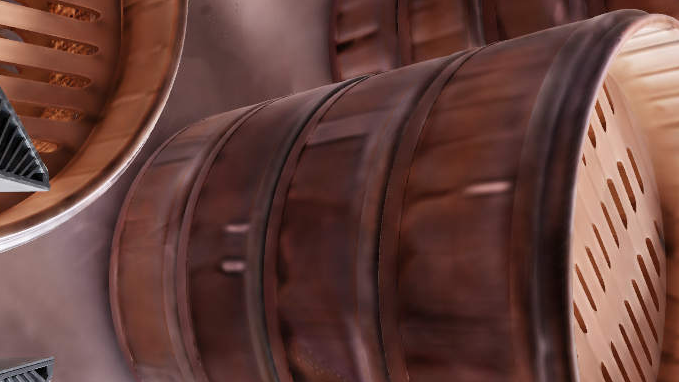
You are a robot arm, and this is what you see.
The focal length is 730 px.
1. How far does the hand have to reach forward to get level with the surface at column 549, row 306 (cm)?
4.6
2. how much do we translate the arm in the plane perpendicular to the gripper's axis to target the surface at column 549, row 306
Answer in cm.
right: 14.8; down: 0.4
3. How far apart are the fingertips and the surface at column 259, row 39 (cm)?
33.1
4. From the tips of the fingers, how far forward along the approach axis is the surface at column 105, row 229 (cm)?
20.1
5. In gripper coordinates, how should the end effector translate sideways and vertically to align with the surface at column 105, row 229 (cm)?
left: 4.9; up: 3.0
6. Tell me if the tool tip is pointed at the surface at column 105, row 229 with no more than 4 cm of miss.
no
